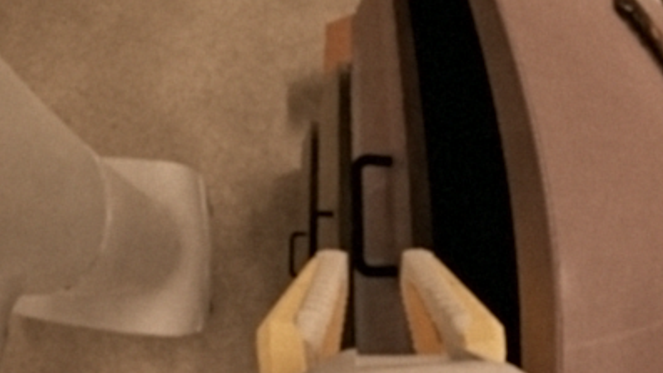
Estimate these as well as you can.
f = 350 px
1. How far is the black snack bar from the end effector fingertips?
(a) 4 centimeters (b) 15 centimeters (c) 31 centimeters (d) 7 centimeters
(c) 31 centimeters
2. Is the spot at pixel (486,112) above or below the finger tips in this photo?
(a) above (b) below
(a) above
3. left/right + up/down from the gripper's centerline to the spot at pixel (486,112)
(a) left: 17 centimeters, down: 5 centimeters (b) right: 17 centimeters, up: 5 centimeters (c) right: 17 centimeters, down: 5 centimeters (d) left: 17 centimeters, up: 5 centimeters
(b) right: 17 centimeters, up: 5 centimeters
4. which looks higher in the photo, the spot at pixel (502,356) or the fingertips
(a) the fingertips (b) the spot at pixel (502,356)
(a) the fingertips
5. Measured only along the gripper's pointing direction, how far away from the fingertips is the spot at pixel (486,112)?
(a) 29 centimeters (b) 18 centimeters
(a) 29 centimeters
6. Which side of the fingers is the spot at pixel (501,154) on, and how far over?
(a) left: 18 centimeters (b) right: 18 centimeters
(b) right: 18 centimeters
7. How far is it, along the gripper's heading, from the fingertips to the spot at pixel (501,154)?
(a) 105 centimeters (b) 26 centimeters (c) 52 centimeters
(b) 26 centimeters
